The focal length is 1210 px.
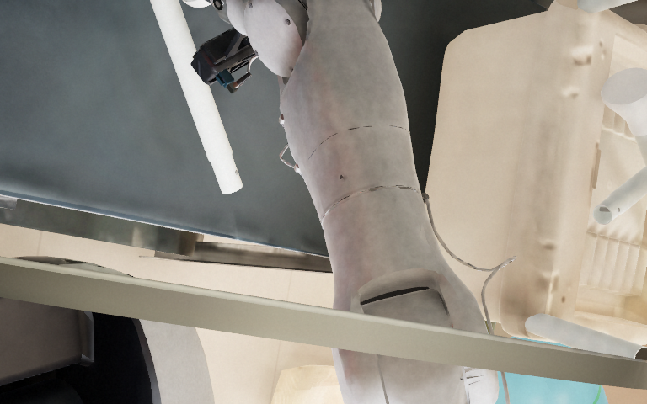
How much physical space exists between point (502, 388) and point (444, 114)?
1460 millimetres

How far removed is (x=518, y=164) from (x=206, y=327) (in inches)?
39.67

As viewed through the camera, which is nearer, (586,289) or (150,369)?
(586,289)

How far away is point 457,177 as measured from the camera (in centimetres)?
156.3

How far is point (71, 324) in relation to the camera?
6.208 feet

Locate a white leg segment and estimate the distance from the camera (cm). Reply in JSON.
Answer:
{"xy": [189, 78], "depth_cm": 122.9}

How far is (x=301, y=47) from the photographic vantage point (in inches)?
38.85

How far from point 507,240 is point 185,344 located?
0.652 meters

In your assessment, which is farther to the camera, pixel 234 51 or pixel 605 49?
pixel 605 49

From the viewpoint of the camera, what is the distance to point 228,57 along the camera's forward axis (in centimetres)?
117.4

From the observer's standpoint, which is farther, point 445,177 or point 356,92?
point 445,177

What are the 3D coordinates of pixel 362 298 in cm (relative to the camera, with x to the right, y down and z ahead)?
(3.0, 7.3, 92.1)

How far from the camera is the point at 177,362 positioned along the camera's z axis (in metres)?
1.897

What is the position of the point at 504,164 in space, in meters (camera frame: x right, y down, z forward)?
(0.224, -0.046, 1.500)

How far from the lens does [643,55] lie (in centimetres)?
156.9

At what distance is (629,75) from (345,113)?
65.2 cm

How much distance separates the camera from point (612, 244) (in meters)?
1.594

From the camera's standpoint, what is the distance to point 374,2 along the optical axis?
1028mm
